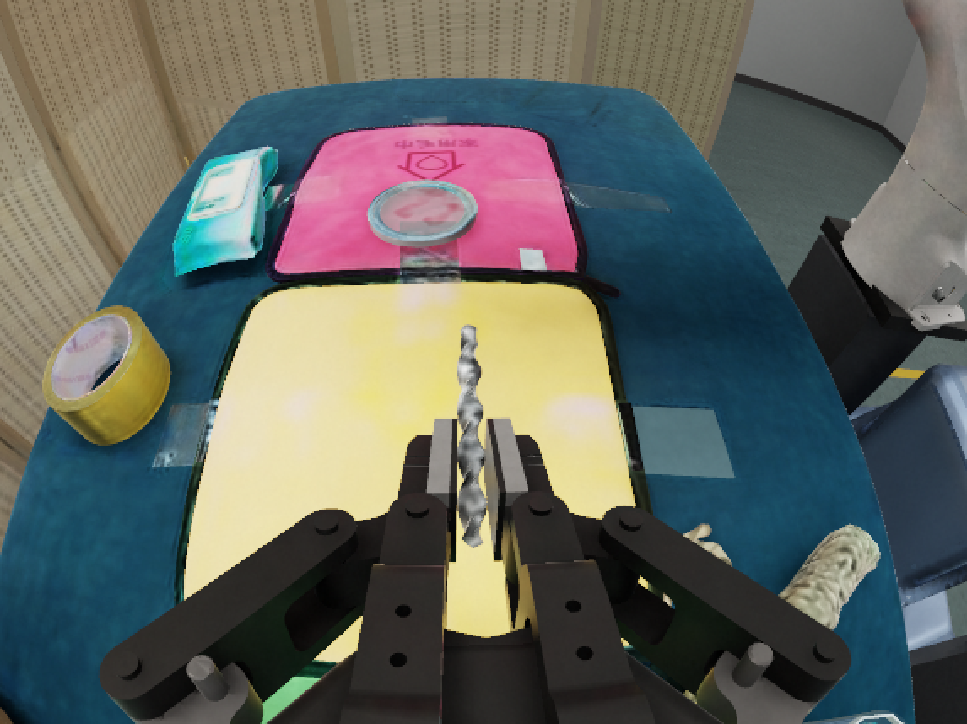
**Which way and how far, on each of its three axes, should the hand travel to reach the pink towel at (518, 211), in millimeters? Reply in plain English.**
For the jaws to reach the pink towel at (518, 211), they need to travel 59 mm right, 41 mm up and 358 mm forward.

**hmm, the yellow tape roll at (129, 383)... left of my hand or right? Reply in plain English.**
The yellow tape roll at (129, 383) is positioned to the gripper's left.

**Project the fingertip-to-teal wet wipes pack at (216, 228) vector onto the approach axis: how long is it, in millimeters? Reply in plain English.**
Ignoring sideways offset, the teal wet wipes pack at (216, 228) is ahead of the fingertips along the approach axis by 296 mm.

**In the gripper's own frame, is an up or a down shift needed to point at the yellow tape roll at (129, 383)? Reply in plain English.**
In the gripper's own frame, the vertical direction toward the yellow tape roll at (129, 383) is down.

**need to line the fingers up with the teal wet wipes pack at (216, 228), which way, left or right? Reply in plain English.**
In the photo, the teal wet wipes pack at (216, 228) is found to the left of the gripper.

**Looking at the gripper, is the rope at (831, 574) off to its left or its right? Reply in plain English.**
The rope at (831, 574) is positioned to the gripper's right.

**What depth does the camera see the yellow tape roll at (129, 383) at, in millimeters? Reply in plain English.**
Measured from the camera, the yellow tape roll at (129, 383) is 285 mm away.

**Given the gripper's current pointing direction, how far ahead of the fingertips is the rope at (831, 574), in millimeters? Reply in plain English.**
The along-axis distance from the fingertips to the rope at (831, 574) works out to 25 mm.

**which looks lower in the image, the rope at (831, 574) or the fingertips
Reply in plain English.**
The rope at (831, 574) is lower in the image.

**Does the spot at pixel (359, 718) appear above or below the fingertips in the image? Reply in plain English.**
The spot at pixel (359, 718) appears below the fingertips in the image.

